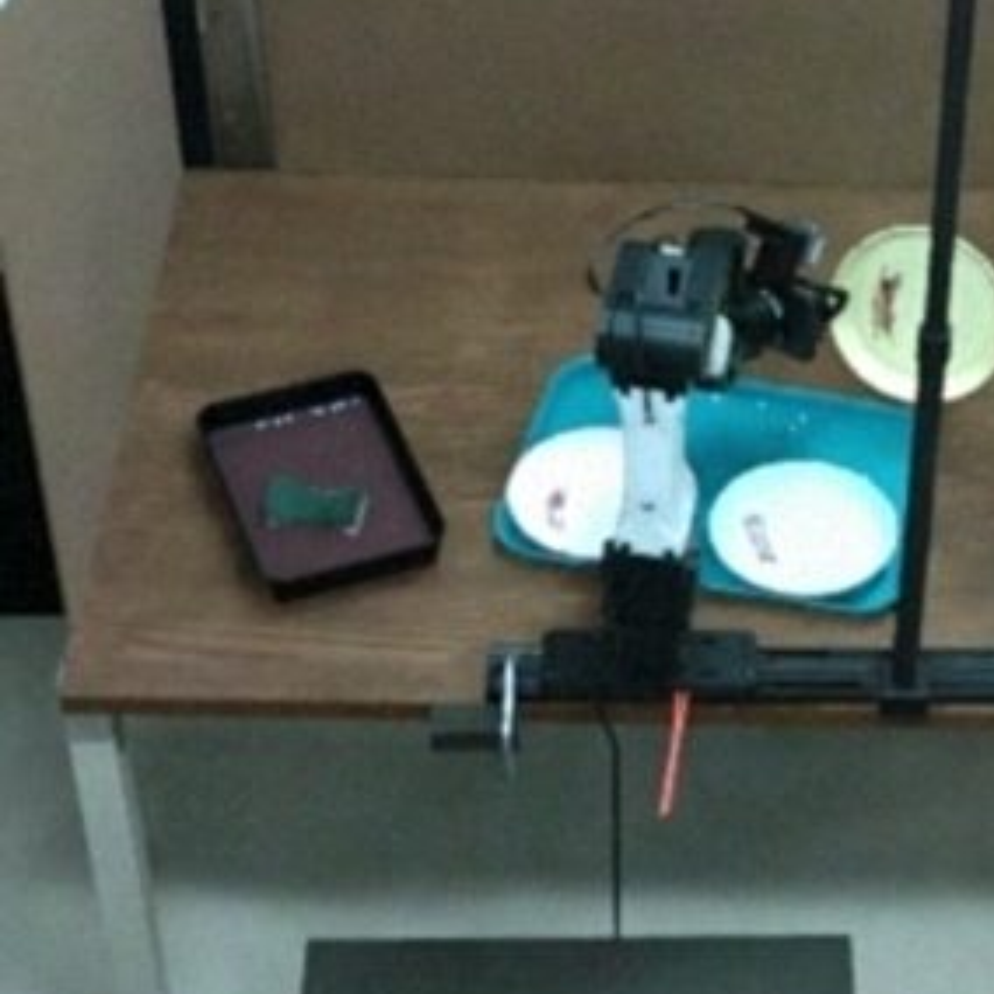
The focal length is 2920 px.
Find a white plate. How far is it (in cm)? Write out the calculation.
Location: (806, 551)
Opposite edges: (711, 530), (895, 530)
Apparent span = 895 - 711 = 184 px
Real span ~ 18.1 cm
Distance = focal length * real span / apparent span = 2920 * 18.1 / 184 = 287.2 cm
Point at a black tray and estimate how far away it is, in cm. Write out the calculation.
Location: (330, 432)
Opposite edges: (234, 520), (408, 449)
Apparent span = sqrt((408 - 234)**2 + (520 - 449)**2) = 188 px
Real span ~ 18.5 cm
Distance = focal length * real span / apparent span = 2920 * 18.5 / 188 = 287.3 cm
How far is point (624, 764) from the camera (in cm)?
362.3
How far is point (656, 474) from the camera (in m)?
2.56
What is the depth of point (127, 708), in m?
2.69
